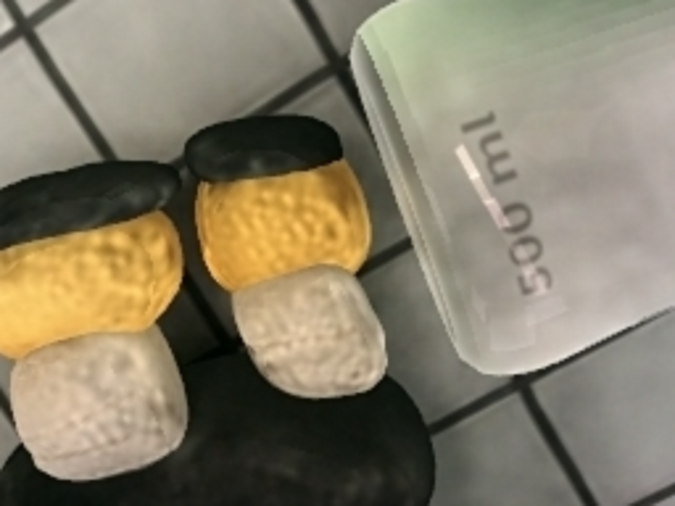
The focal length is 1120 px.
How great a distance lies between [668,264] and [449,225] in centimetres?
3.3

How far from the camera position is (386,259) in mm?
221

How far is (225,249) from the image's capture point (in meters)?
0.182

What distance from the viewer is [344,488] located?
0.592 feet

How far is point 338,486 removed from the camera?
0.180 m

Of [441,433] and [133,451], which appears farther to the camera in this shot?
[441,433]

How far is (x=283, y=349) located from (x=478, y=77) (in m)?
0.054

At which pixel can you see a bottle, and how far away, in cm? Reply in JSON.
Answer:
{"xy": [523, 90], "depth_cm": 15.6}

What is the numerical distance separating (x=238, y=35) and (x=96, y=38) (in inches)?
1.03

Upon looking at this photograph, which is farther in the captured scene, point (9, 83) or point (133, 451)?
point (9, 83)

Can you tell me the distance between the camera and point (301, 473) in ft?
0.584

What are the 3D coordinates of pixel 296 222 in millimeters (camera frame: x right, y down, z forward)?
(-7, -5, 180)

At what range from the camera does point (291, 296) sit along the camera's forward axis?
0.181 m

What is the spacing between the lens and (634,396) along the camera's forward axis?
0.765ft

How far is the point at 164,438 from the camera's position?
0.573 feet

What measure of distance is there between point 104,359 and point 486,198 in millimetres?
63

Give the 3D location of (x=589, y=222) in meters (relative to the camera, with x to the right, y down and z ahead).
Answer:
(0.034, -0.004, 0.158)
